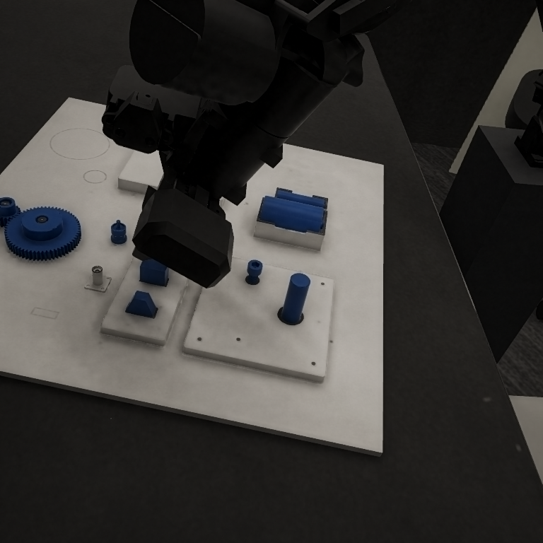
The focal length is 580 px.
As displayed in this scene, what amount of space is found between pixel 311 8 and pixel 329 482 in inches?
11.78

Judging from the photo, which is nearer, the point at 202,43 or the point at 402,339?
the point at 202,43

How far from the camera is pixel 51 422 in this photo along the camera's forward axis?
0.398 m

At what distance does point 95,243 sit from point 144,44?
0.252 meters

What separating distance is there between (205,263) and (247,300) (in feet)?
0.431

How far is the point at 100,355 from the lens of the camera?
435 millimetres

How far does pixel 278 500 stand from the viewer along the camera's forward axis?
1.257 ft

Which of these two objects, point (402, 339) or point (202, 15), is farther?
point (402, 339)

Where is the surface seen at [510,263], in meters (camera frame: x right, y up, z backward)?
(0.339, 0.012, -0.826)

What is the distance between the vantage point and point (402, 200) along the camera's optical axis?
2.155 ft

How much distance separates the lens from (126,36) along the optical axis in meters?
0.854

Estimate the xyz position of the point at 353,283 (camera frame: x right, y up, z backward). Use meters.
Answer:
(0.076, -0.011, -0.535)

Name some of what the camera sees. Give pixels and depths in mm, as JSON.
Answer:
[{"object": "large blue gear", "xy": [55, 244], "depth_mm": 497}, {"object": "blue grooved cylinder", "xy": [117, 236], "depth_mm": 518}, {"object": "blue cylinder peg", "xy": [291, 316], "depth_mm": 471}, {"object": "thin blue cylinder", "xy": [298, 199], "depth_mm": 593}, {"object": "large blue cylinder", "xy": [272, 211], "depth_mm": 547}, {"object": "blue trapezoidal peg", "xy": [141, 307], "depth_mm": 452}]

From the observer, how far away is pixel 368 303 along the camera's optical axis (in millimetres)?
519

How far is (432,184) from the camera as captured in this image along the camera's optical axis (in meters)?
2.084

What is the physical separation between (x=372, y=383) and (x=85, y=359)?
219 mm

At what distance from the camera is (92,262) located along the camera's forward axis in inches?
19.80
